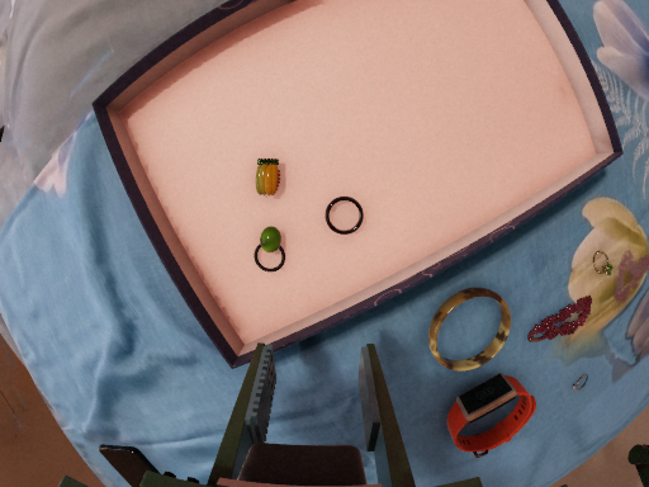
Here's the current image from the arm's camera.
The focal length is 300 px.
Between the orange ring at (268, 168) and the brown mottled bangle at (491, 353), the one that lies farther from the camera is the brown mottled bangle.
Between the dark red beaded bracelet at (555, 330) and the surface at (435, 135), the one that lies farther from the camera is the dark red beaded bracelet at (555, 330).
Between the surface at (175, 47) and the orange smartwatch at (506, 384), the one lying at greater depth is the orange smartwatch at (506, 384).
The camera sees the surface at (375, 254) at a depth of 177 mm.
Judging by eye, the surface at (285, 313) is 186 mm from the camera.
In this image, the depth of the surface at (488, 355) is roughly 183 mm.
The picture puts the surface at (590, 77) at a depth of 127 mm.
